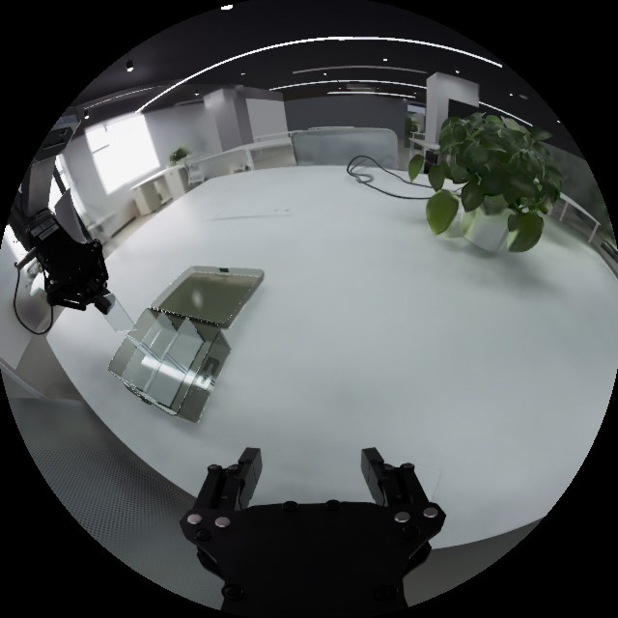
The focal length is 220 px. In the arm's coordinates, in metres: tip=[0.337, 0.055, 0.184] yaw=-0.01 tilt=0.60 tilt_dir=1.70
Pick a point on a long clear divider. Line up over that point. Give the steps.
Long clear divider: at (188, 348)
Where the gripper would land: (319, 461)
Offset right in the image ≈ -0.163 m
Offset up in the image ≈ 0.122 m
Image right, in the arm's axes = (cos(yaw), sin(yaw)) = (cos(-0.01), sin(-0.01)) = (1.000, -0.010)
Image up, in the arm's axes = (-sin(yaw), cos(yaw)) = (0.010, 1.000)
Move = offset right * image right + offset up * image up = -0.163 * (1.000, -0.010) + 0.122 * (0.010, 1.000) = (-0.162, 0.124) m
Target = tip + move = (0.337, 0.055) + (-0.162, 0.124) = (0.175, 0.179) m
Distance to move = sqrt((-0.162)^2 + 0.124^2) = 0.204 m
Lined up before the move (within 0.02 m)? 0.204 >= 0.02, so no
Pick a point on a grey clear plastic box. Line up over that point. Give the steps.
Grey clear plastic box: at (201, 294)
Where the gripper would land: (319, 461)
Offset right in the image ≈ -0.176 m
Offset up in the image ≈ 0.218 m
Image right, in the arm's axes = (cos(yaw), sin(yaw)) = (cos(-0.01), sin(-0.01)) = (1.000, -0.010)
Image up, in the arm's axes = (-sin(yaw), cos(yaw)) = (0.010, 1.000)
Move = offset right * image right + offset up * image up = -0.176 * (1.000, -0.010) + 0.218 * (0.010, 1.000) = (-0.174, 0.220) m
Target = tip + move = (0.337, 0.055) + (-0.174, 0.220) = (0.163, 0.275) m
Distance to move = sqrt((-0.174)^2 + 0.220^2) = 0.280 m
Lined up before the move (within 0.02 m)? 0.280 >= 0.02, so no
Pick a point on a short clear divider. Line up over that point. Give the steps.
Short clear divider: at (126, 323)
Where the gripper would land: (319, 461)
Offset right in the image ≈ -0.193 m
Offset up in the image ≈ 0.100 m
Image right, in the arm's axes = (cos(yaw), sin(yaw)) = (cos(-0.01), sin(-0.01)) = (1.000, -0.010)
Image up, in the arm's axes = (-sin(yaw), cos(yaw)) = (0.010, 1.000)
Move = offset right * image right + offset up * image up = -0.193 * (1.000, -0.010) + 0.100 * (0.010, 1.000) = (-0.192, 0.102) m
Target = tip + move = (0.337, 0.055) + (-0.192, 0.102) = (0.145, 0.157) m
Distance to move = sqrt((-0.192)^2 + 0.102^2) = 0.217 m
Lined up before the move (within 0.02 m)? 0.217 >= 0.02, so no
